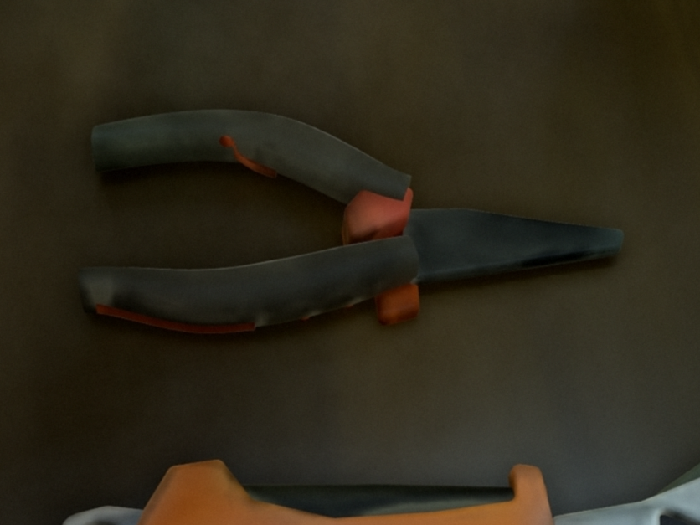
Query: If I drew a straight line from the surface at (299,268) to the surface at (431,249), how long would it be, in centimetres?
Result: about 4.4 cm
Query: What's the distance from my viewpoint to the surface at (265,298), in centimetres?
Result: about 25.7 cm
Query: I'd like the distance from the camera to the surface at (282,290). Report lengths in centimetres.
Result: about 25.8 cm
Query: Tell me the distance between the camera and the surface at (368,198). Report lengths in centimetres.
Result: about 28.3 cm
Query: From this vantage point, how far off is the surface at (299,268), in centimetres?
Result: about 26.2 cm
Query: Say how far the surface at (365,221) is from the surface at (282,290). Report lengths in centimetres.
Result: about 3.6 cm
